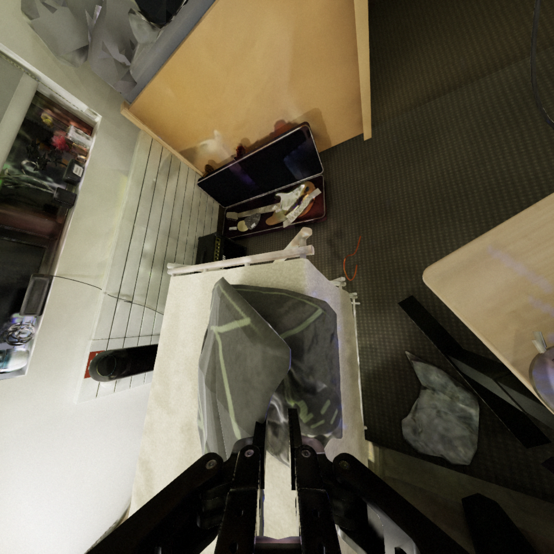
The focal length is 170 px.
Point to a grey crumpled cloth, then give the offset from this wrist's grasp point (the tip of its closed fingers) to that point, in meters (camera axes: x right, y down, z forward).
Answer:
(452, 421), offset (0.830, 0.571, 0.684)

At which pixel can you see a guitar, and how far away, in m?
(284, 207), 1.474 m

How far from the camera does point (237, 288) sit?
286 mm

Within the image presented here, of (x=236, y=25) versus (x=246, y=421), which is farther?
(x=236, y=25)

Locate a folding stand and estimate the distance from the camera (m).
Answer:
[294,251], 0.271 m

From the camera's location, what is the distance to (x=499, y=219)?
884 mm

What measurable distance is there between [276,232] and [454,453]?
5.471ft

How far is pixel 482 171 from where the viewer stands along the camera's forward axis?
0.953 meters

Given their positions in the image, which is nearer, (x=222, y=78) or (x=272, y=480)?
(x=272, y=480)

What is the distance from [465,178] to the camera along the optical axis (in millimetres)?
984

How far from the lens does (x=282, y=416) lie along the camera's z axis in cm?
19.5

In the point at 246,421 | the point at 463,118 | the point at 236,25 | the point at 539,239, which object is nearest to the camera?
the point at 246,421

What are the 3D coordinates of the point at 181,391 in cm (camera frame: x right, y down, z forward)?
(-17.8, 21.3, 32.1)

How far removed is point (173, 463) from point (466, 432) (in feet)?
4.011

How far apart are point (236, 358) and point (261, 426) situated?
2.01 inches

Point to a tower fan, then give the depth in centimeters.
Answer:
[109,368], 79.9 centimeters

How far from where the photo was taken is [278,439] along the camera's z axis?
213 millimetres

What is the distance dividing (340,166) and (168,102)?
125.9cm

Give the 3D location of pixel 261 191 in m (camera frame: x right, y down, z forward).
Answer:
(-0.149, -0.795, 1.609)

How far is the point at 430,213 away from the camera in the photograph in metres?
1.030

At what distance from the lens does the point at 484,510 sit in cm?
50.3
